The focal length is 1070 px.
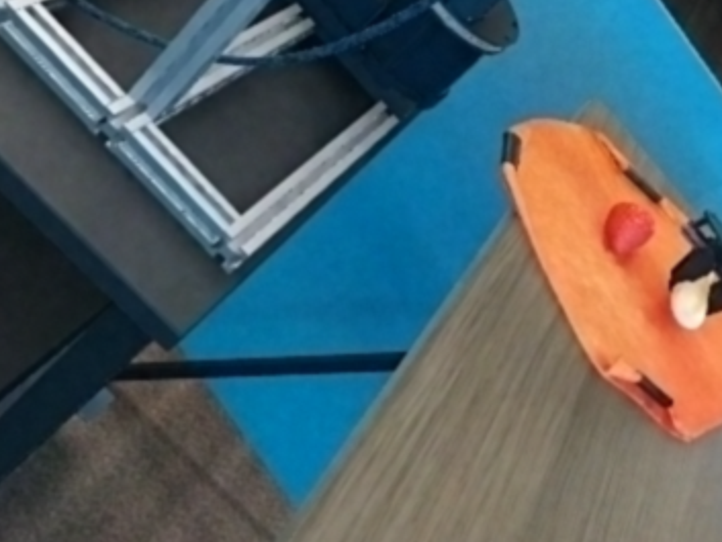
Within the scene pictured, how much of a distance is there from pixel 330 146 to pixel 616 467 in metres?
0.29

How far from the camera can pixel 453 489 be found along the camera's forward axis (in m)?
0.58

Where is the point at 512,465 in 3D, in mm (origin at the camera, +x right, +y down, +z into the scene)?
(91, 117, 630)

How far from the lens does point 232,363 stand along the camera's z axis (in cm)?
134.6

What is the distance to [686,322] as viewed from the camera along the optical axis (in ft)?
2.68

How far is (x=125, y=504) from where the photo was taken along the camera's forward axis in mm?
1369

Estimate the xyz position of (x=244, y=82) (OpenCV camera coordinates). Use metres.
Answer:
(-0.075, -0.126, 0.748)

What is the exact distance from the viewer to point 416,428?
59.3cm

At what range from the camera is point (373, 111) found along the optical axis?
0.79m

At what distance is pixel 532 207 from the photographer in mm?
811

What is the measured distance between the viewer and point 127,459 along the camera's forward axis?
1407mm

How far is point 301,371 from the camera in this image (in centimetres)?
130.0

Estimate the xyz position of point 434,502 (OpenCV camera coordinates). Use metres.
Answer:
(0.040, 0.125, 0.570)

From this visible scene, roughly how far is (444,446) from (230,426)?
0.97 meters

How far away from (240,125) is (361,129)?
89 millimetres
